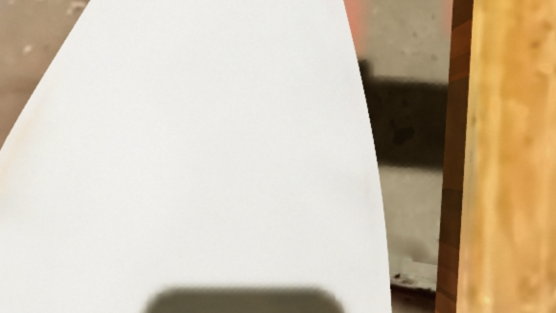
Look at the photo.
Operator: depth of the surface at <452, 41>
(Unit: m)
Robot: 0.122 m
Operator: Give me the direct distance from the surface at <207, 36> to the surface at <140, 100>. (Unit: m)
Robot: 0.020 m
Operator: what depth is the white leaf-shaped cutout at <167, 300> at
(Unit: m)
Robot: 0.086 m
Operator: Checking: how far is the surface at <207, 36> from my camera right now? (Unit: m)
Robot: 0.090 m
